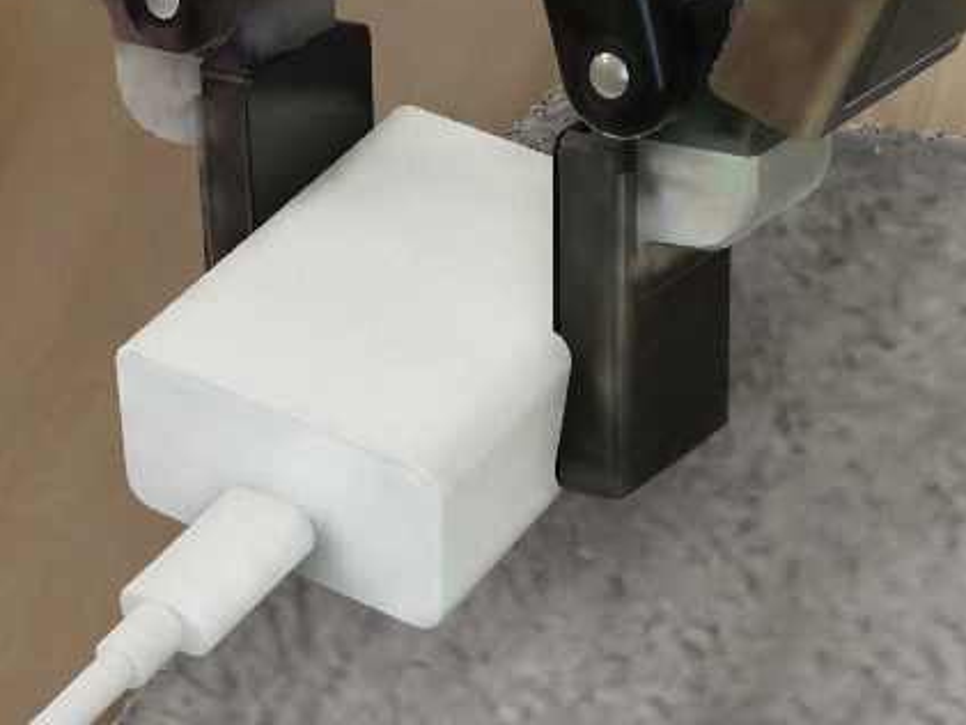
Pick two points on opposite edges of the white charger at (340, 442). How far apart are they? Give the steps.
Actual size ≈ 4.3 cm
Opposite edges: (119, 391), (559, 494)
Apparent size = √((559 - 119)² + (494 - 391)²) = 452 px
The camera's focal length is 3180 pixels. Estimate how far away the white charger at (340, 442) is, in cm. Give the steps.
Distance from the camera = focal length × actual size / apparent size = 3180 × 4.3 / 452 = 30.3 cm
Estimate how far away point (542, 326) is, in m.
0.301
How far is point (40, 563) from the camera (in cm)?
38.2
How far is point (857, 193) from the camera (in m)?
0.364
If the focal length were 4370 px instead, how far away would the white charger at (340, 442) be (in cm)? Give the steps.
Distance from the camera = focal length × actual size / apparent size = 4370 × 4.3 / 452 = 41.6 cm
